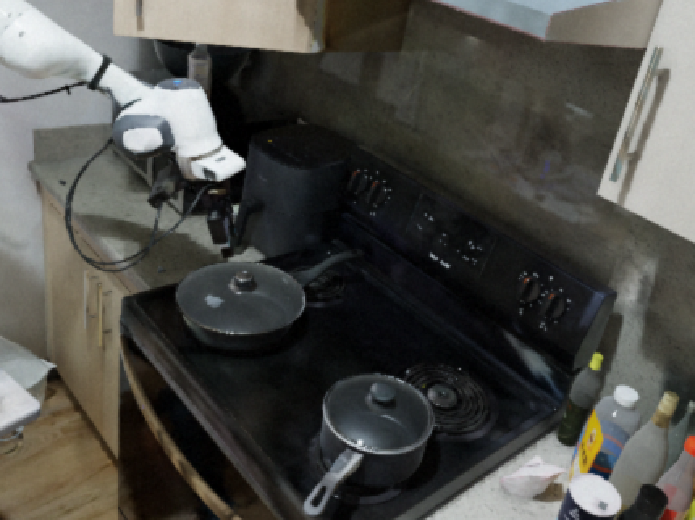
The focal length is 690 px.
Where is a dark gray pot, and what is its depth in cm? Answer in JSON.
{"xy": [341, 451], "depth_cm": 112.5}
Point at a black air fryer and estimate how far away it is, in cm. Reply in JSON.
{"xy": [298, 154], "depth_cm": 176.2}
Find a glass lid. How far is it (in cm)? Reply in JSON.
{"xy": [282, 296], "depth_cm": 144.1}
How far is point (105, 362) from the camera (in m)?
1.998
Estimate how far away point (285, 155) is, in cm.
174.3
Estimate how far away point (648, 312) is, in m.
1.366
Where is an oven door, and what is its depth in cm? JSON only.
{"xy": [176, 491], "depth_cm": 142.6}
